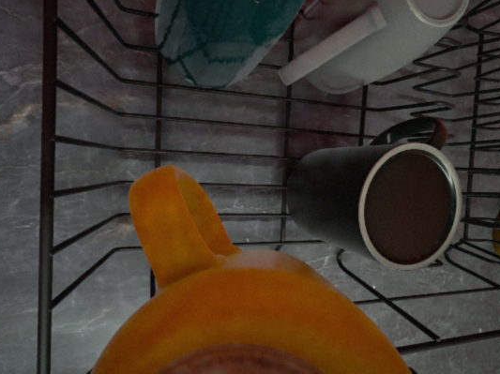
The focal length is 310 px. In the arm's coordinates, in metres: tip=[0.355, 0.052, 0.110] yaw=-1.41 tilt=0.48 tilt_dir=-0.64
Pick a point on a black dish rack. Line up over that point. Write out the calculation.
Black dish rack: pixel (50, 151)
Spot straight below the gripper: (177, 236)
Offset right in the image ≈ -0.066 m
Offset up in the image ≈ 0.067 m
Image right, in the arm's axes = (cos(yaw), sin(yaw)) = (cos(-1.41), sin(-1.41)) = (0.160, -0.987)
Image up, in the arm's axes = (-sin(yaw), cos(yaw)) = (0.987, 0.160)
Move = offset right · image right + offset up · image up = -0.066 · (0.160, -0.987) + 0.067 · (0.987, 0.160) = (0.056, 0.076) m
Goal = tip + move = (0.355, 0.052) + (0.056, 0.076) = (0.411, 0.128) m
Length of the move = √(0.056² + 0.076²) = 0.094 m
Lined up to begin with (within 0.02 m)? 0.094 ≥ 0.02, so no
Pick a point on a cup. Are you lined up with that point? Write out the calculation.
Cup: pixel (369, 199)
Spot straight below the gripper: (177, 236)
Offset right in the image ≈ 0.099 m
Offset up in the image ≈ 0.043 m
Image right, in the arm's axes = (cos(yaw), sin(yaw)) = (cos(-1.41), sin(-1.41)) = (0.160, -0.987)
Image up, in the arm's axes = (-sin(yaw), cos(yaw)) = (0.987, 0.160)
Move = offset right · image right + offset up · image up = 0.099 · (0.160, -0.987) + 0.043 · (0.987, 0.160) = (0.058, -0.091) m
Goal = tip + move = (0.355, 0.052) + (0.058, -0.091) = (0.413, -0.039) m
Length of the move = √(0.058² + (-0.091)²) = 0.108 m
Lined up (within 0.02 m)? 0.108 ≥ 0.02, so no
